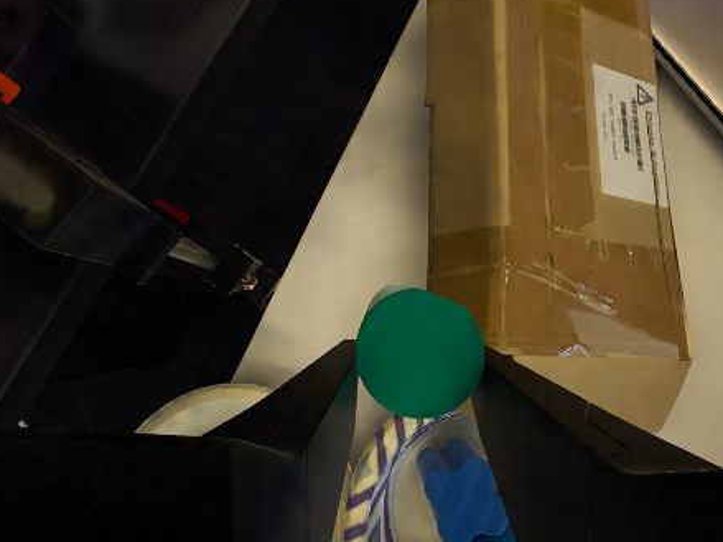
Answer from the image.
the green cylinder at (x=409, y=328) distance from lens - 9.2 centimeters.
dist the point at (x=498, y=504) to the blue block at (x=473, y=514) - 1.3 centimeters.
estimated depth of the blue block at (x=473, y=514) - 20.6 centimeters.
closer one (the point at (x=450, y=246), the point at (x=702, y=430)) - The point at (x=450, y=246).
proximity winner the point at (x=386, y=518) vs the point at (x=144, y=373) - The point at (x=386, y=518).
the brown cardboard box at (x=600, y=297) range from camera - 18.7 centimeters.
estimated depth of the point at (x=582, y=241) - 18.7 centimeters.
